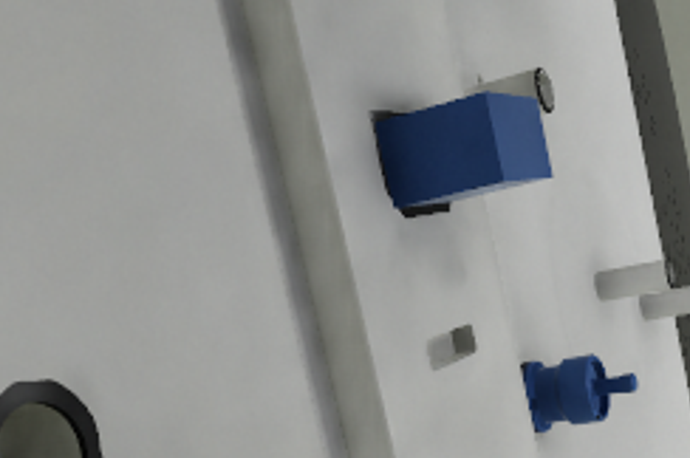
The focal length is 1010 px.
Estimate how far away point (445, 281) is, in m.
0.153
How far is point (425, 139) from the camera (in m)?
0.137
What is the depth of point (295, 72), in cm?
12.6
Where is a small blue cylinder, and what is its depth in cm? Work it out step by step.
Position in the image: (589, 388)
Edges: (575, 356), (587, 423)
Size in the image = √((587 - 575)² + (423 - 356)²) = 68 px
Actual size ≈ 1.3 cm
Distance from the camera = focal length × actual size / size in the image = 1010 × 1.3 / 68 = 19.3 cm
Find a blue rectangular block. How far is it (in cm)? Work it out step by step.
Position in the image: (459, 139)
Edges: (452, 99), (475, 194)
Size in the image = √((475 - 452)² + (194 - 99)²) = 98 px
Actual size ≈ 1.3 cm
Distance from the camera = focal length × actual size / size in the image = 1010 × 1.3 / 98 = 13.4 cm
